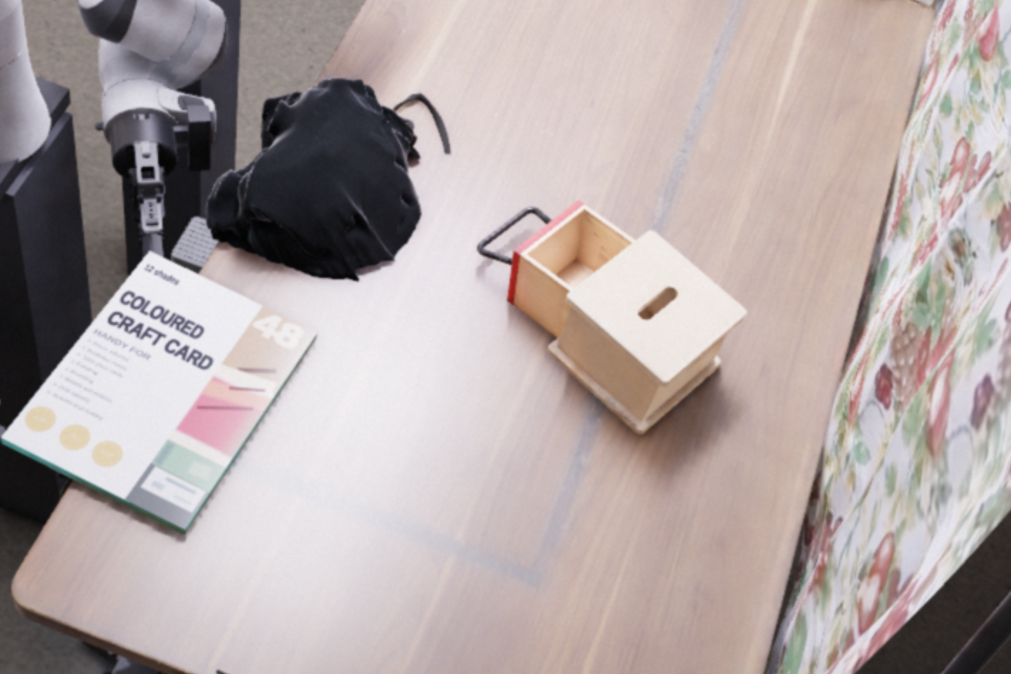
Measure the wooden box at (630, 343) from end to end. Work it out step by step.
Actual size ≈ 18.5 cm
Opposite edges: (588, 390), (698, 269)
Size in the image = √((698 - 588)² + (390 - 269)²) = 164 px
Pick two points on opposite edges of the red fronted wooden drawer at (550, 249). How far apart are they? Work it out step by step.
Actual size ≈ 14.4 cm
Opposite edges: (509, 302), (585, 205)
Size in the image = √((585 - 509)² + (302 - 205)²) = 123 px
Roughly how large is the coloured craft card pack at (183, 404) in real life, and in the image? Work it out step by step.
Actual size ≈ 21.8 cm
Opposite edges: (82, 336), (244, 445)
Size in the image = √((244 - 82)² + (445 - 336)²) = 195 px
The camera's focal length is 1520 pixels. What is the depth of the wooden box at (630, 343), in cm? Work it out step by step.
Distance = focal length × actual size / size in the image = 1520 × 18.5 / 164 = 171.5 cm
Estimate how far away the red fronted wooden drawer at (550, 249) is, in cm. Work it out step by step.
Distance = focal length × actual size / size in the image = 1520 × 14.4 / 123 = 178.0 cm
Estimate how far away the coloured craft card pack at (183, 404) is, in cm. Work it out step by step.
Distance = focal length × actual size / size in the image = 1520 × 21.8 / 195 = 169.9 cm
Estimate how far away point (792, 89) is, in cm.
208.0
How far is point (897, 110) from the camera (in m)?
2.096
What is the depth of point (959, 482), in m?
1.173
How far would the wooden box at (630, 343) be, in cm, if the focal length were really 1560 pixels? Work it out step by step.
Distance = focal length × actual size / size in the image = 1560 × 18.5 / 164 = 176.0 cm
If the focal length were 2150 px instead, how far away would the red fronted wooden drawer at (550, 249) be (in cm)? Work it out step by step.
Distance = focal length × actual size / size in the image = 2150 × 14.4 / 123 = 251.7 cm
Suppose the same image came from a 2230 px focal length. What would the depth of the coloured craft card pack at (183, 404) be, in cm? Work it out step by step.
Distance = focal length × actual size / size in the image = 2230 × 21.8 / 195 = 249.3 cm
